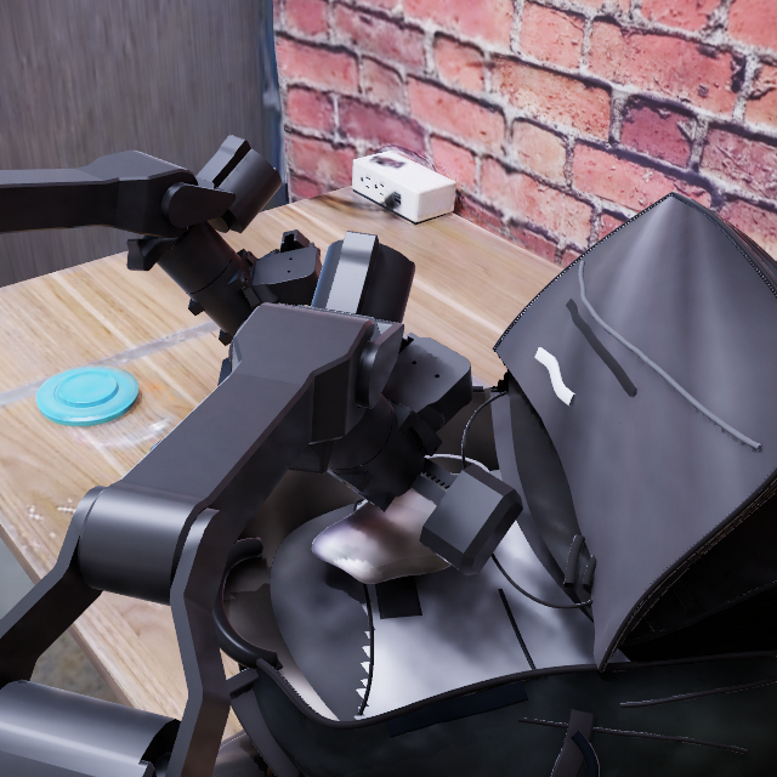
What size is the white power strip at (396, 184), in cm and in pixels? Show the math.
True size ≈ 15.6 cm
Edges: (353, 163), (451, 211)
Size in pixels = √((451 - 353)² + (211 - 163)²) = 109 px
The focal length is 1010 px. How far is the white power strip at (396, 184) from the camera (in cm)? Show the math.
Distance from the camera = focal length × true size / size in pixels = 1010 × 15.6 / 109 = 144.6 cm
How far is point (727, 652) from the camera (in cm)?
59.4
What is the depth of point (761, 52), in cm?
94.3
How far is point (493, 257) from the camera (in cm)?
127.7
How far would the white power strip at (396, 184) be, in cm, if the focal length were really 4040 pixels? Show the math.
Distance from the camera = focal length × true size / size in pixels = 4040 × 15.6 / 109 = 578.2 cm
